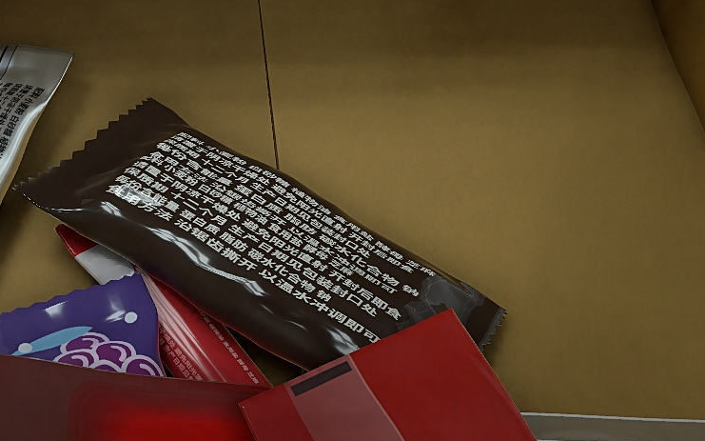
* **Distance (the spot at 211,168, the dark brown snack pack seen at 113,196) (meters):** 0.025
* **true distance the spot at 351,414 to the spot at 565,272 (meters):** 0.081
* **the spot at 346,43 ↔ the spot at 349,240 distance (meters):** 0.079
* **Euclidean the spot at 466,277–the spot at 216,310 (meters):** 0.067
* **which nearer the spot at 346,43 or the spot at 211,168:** spot at 211,168
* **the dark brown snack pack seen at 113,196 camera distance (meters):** 0.203
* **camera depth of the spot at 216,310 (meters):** 0.194
